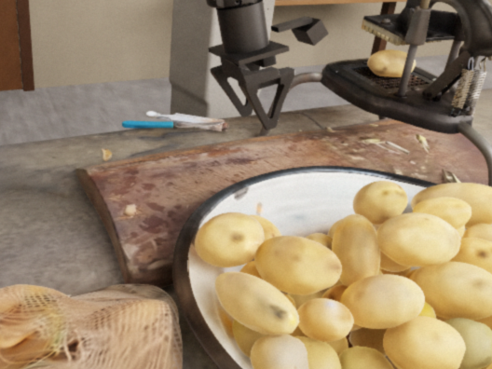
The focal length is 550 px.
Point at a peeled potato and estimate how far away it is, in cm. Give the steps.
Position in the image: (375, 302)
Opposite edges: (370, 275), (395, 325)
Apparent size = √((395 − 370)² + (325 − 275)²) = 56 px
Real size ≈ 5.1 cm
Depth = focal length × real size / apparent size = 550 × 5.1 / 56 = 50.1 cm
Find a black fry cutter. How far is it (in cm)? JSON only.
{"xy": [427, 102], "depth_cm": 84.3}
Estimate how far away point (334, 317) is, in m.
0.508
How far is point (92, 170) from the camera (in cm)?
84.1
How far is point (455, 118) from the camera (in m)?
0.810
